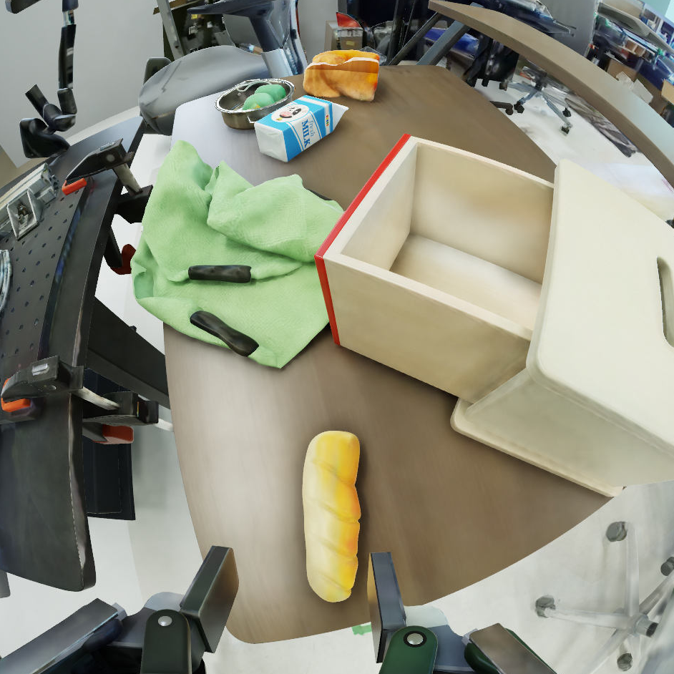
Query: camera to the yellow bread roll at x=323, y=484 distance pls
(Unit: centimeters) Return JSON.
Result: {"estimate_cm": 16.0}
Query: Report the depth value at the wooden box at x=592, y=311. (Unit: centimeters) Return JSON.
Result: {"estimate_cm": 10.5}
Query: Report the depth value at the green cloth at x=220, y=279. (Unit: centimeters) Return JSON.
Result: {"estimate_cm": 23.2}
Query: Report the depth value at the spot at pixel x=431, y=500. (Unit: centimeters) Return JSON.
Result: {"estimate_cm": 17.8}
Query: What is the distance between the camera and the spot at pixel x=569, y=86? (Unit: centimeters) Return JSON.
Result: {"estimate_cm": 19.8}
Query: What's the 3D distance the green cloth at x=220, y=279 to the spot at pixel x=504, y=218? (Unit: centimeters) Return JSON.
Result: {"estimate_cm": 20.2}
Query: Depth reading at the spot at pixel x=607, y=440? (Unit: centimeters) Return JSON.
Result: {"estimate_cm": 11.7}
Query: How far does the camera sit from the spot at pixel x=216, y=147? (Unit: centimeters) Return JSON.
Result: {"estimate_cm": 32.2}
